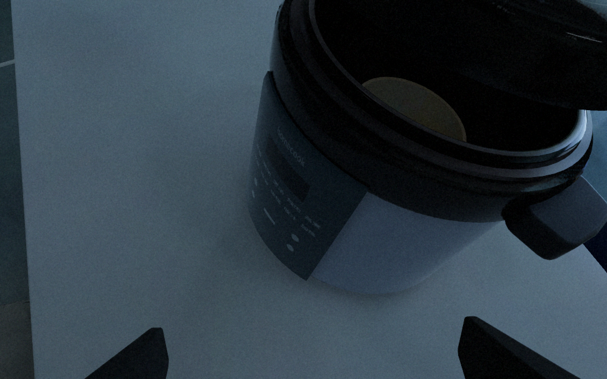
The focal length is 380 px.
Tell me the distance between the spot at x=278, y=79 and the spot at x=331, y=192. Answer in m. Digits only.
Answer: 0.085
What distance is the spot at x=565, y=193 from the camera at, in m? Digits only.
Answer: 0.256
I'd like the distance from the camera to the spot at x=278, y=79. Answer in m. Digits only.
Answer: 0.259
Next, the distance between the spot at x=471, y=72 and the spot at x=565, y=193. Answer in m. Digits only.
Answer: 0.145
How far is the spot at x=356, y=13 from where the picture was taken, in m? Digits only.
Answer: 0.355
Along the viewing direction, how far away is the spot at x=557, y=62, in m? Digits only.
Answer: 0.158
